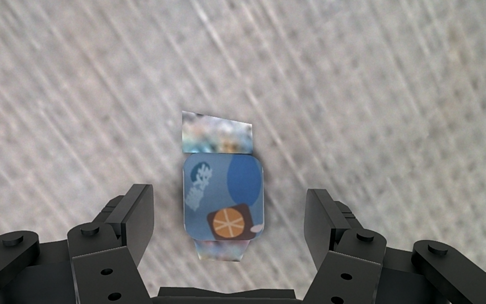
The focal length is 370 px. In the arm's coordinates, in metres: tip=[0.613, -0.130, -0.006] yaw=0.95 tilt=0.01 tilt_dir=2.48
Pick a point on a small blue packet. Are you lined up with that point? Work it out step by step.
Small blue packet: pixel (223, 234)
Spot straight below the gripper: (230, 199)
Offset right in the picture: about -0.002 m
Offset up in the picture: about -0.018 m
Picture right, in the arm's axes = (cos(yaw), sin(yaw)) = (cos(0.95), sin(0.95)) = (0.582, 0.813)
Picture up, in the arm's axes = (-sin(yaw), cos(yaw)) = (-0.813, 0.582)
Move = offset right * picture right + offset up * picture up = -0.002 * (0.582, 0.813) + (-0.018) * (-0.813, 0.582) = (0.013, -0.012) m
New position = tip + move = (0.613, -0.130) + (0.013, -0.012) = (0.626, -0.142) m
Distance to move = sqrt(0.013^2 + (-0.012)^2) = 0.018 m
Lined up (within 0.02 m)? 0.018 < 0.02, so yes
